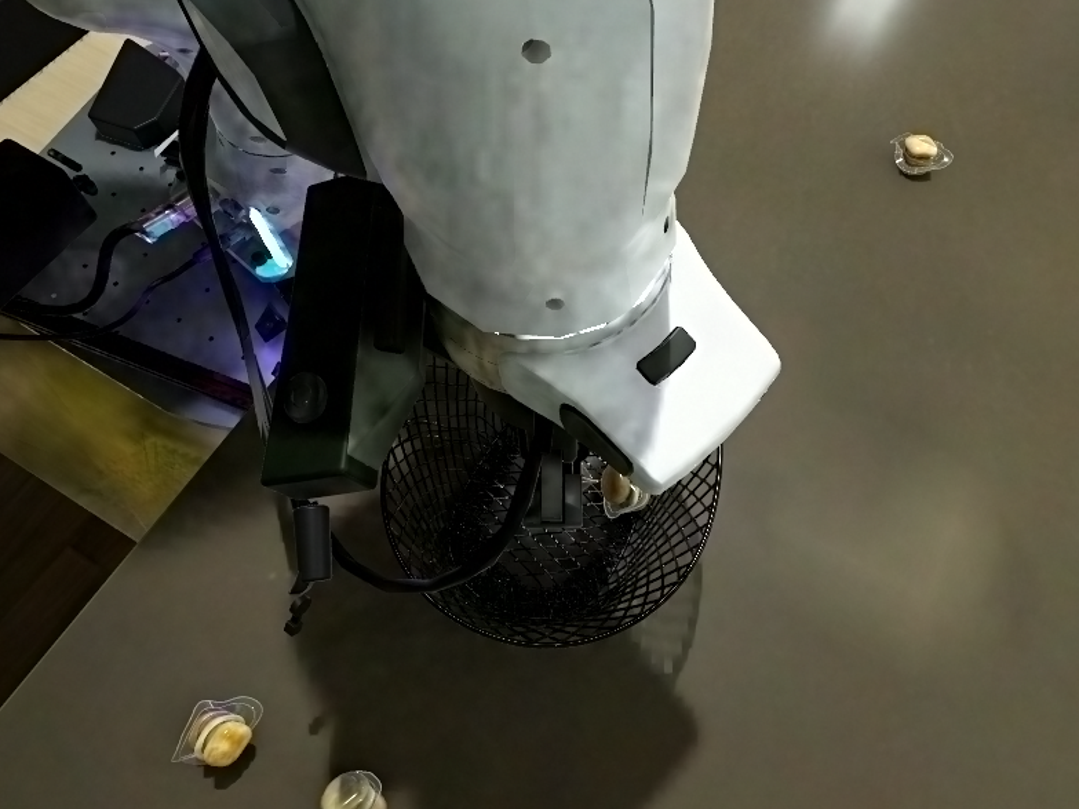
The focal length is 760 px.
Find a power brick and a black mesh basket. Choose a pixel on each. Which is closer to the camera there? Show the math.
Power brick: pixel (152, 91), depth: about 80.8 cm
Black mesh basket: pixel (433, 601), depth: about 35.8 cm
Comparison: 35.8 < 80.8
Closer: black mesh basket
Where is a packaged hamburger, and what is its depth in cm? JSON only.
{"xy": [915, 149], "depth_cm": 60.3}
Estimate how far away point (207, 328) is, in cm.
72.8
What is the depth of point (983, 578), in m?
0.49
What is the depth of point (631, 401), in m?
0.24
